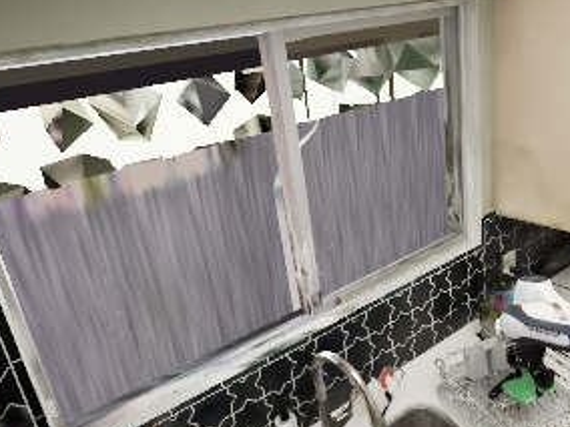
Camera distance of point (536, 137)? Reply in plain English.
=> Depth: 1.56 m.
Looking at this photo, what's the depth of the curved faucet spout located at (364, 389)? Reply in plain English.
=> About 1.13 m.
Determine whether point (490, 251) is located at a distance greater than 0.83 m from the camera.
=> yes
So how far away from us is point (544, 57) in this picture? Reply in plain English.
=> The camera is 1.45 m from point (544, 57).
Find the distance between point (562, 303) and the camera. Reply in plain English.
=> It's roughly 1.13 m from the lens.
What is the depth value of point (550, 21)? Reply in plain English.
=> Approximately 1.40 m.
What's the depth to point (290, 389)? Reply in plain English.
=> 1.38 m or so.
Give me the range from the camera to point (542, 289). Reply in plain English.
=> It's roughly 1.16 m from the lens.
